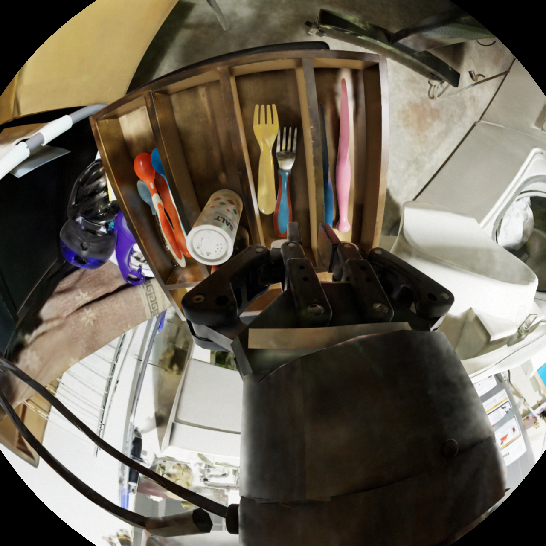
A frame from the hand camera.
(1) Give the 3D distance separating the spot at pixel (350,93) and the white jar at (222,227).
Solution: 19.1 centimeters
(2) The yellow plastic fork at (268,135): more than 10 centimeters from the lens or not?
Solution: yes
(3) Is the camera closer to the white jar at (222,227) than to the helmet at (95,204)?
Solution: yes
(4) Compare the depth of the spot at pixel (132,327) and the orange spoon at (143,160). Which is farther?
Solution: the spot at pixel (132,327)
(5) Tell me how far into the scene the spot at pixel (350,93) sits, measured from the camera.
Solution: 16.8 centimeters
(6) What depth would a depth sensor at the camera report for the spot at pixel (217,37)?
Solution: 48.2 centimeters
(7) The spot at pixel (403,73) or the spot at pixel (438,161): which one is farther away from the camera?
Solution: the spot at pixel (438,161)
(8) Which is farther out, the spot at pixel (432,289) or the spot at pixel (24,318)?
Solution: the spot at pixel (24,318)
